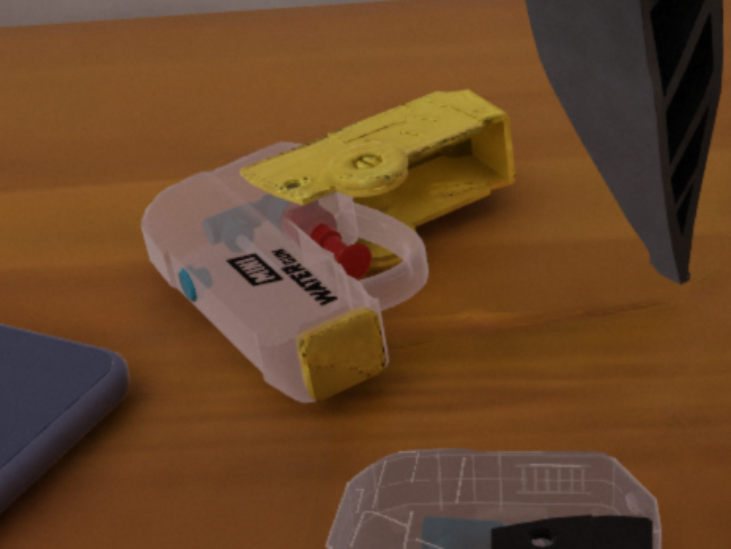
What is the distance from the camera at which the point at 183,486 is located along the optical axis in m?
0.323

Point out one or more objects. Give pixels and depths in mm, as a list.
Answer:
- yellow water gun (251, 240): 370 mm

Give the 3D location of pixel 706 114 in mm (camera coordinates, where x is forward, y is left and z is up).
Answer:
(222, -50, 24)

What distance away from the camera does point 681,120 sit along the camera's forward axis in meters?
0.222

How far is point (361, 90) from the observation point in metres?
0.507

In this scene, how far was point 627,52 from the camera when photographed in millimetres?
209

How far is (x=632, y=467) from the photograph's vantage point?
12.50 inches

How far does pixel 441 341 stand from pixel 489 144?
78 millimetres

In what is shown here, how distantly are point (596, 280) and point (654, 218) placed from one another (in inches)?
6.03

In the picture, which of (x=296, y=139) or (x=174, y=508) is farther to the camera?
(x=296, y=139)

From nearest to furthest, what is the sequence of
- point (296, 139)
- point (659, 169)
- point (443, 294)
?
point (659, 169), point (443, 294), point (296, 139)

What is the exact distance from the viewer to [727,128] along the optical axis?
0.460 m

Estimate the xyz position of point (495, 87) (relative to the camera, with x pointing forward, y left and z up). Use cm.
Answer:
(50.1, -4.4, 6.3)

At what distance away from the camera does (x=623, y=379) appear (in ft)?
1.137

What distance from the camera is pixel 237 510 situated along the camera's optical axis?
1.031ft

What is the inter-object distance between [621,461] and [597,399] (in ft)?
0.077

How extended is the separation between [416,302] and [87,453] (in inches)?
3.79

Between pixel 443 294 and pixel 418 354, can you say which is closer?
pixel 418 354
